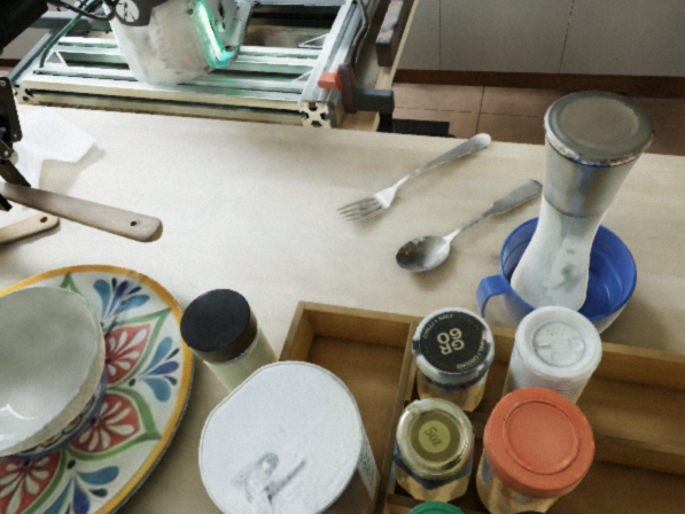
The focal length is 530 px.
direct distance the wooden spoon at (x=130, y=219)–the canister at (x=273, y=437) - 295 mm
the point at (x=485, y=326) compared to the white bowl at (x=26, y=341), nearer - The point at (x=485, y=326)
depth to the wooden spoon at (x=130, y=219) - 493 mm
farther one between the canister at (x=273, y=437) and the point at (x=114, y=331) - The point at (x=114, y=331)
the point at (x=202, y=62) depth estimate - 760 mm
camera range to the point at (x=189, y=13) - 717 mm
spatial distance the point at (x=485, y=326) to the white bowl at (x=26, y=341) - 403 mm
